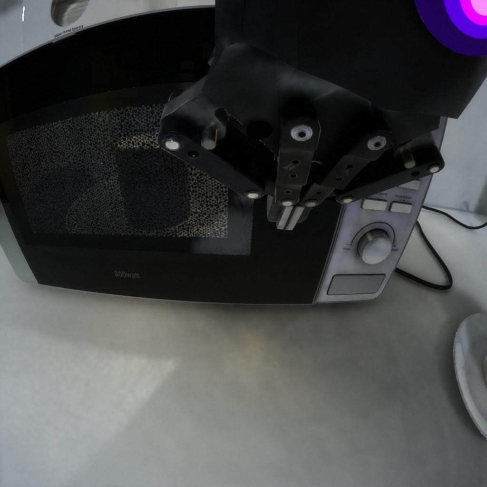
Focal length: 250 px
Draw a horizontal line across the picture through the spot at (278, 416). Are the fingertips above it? Yes.
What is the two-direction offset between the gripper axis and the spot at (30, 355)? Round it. The gripper should go 24 centimeters left and 13 centimeters down.
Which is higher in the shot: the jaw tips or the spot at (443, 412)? The jaw tips are higher in the shot.
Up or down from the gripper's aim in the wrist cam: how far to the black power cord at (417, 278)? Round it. Looks like 3 centimeters down.
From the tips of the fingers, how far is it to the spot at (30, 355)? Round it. Around 27 centimeters, I'd say.
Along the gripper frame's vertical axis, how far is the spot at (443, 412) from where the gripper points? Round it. About 18 centimeters down.
